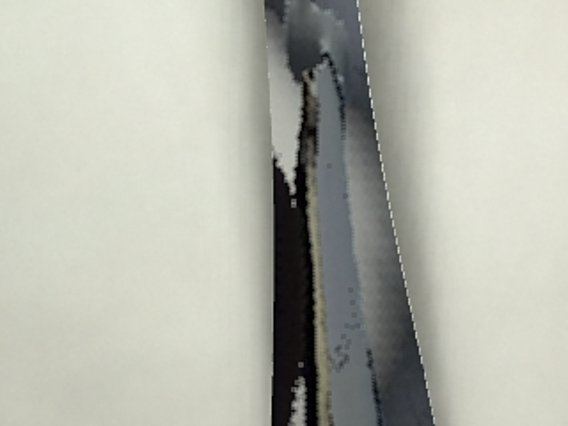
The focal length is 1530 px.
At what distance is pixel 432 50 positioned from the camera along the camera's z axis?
0.129 m

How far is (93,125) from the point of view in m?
0.135

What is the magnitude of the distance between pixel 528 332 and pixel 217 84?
37mm

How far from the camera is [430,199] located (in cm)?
13.6

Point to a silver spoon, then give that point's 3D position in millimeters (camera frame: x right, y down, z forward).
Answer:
(354, 339), at (6, 11, 139)

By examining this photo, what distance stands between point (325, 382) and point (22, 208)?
32 mm

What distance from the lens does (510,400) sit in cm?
14.6

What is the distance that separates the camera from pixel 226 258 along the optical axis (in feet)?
0.460

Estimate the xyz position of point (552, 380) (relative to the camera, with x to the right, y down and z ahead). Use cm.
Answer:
(2.5, 1.6, 14.4)

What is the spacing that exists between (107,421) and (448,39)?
5.1 centimetres

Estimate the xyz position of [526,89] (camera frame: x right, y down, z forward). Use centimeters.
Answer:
(2.1, -1.1, 13.1)

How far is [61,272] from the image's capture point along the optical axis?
142 millimetres

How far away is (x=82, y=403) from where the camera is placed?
14.8 centimetres

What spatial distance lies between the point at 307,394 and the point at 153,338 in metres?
0.015

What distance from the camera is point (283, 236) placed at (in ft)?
0.436
